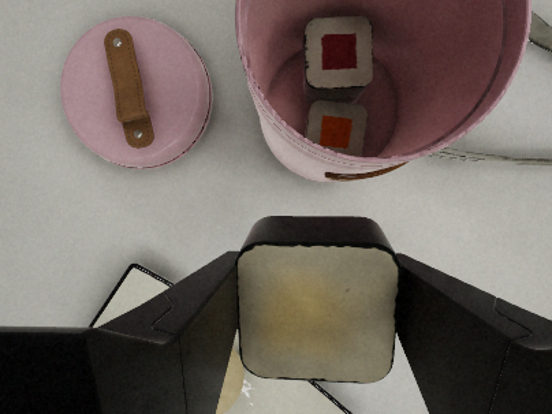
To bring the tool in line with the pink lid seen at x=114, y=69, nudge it left.
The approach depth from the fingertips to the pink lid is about 181 mm.
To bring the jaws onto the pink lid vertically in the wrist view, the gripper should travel 58 mm up.
